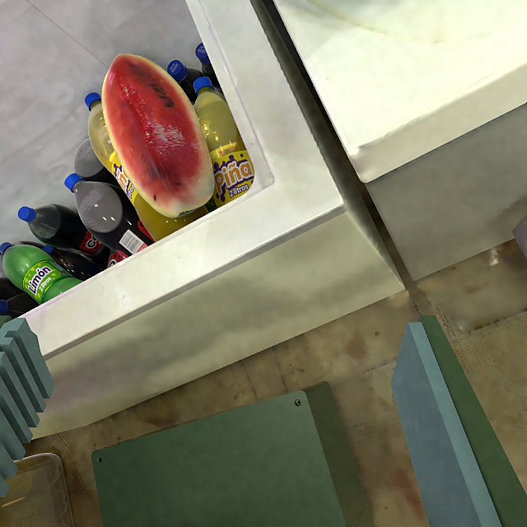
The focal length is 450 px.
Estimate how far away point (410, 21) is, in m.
0.290
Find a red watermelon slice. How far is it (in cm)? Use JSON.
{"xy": [157, 166], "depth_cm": 60.4}
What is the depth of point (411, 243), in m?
0.619
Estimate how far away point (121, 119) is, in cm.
66.3
